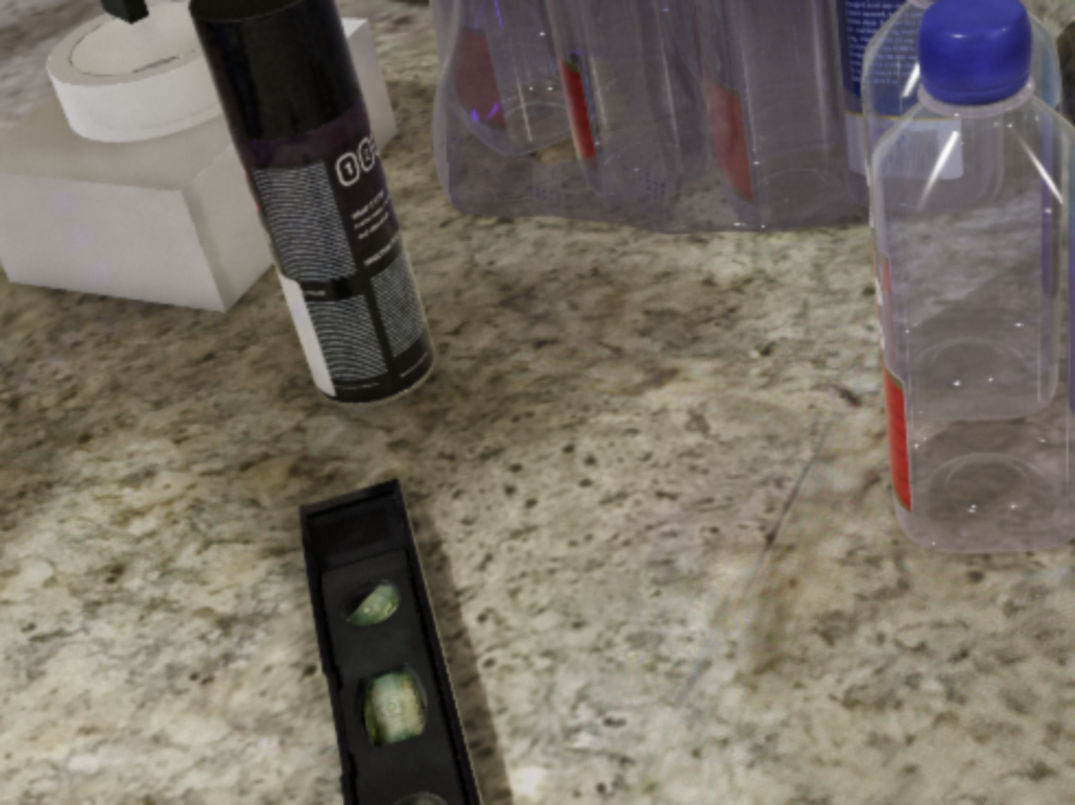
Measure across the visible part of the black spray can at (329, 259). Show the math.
Physical size: about 5.1 cm
Edges: (278, 274), (404, 239)
Size in pixels = sqrt((404 - 278)^2 + (274 - 239)^2) = 131 px
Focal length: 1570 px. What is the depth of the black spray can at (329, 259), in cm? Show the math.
Distance from the camera = focal length * physical size / size in pixels = 1570 * 5.1 / 131 = 61.1 cm
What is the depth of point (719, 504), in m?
0.555
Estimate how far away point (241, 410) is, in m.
0.657
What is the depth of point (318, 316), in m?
0.616
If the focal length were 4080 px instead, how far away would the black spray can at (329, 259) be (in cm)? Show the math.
Distance from the camera = focal length * physical size / size in pixels = 4080 * 5.1 / 131 = 158.8 cm
